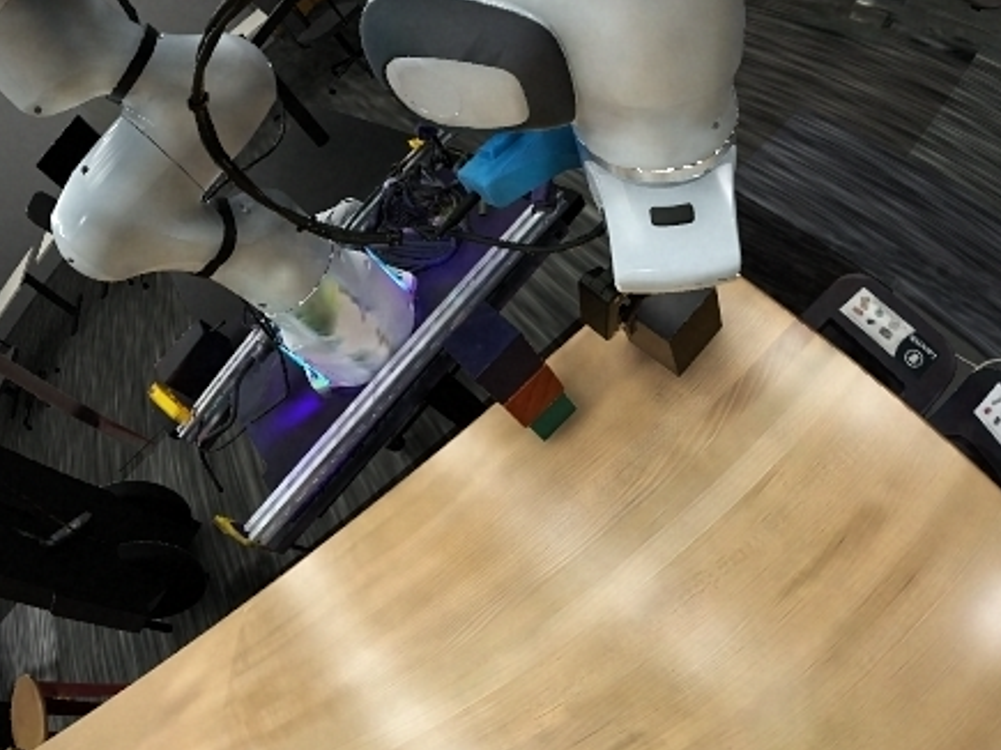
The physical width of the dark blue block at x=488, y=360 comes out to 0.049 m.
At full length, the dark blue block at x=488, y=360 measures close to 0.069 m.
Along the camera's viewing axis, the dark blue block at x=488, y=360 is 0.399 m out.
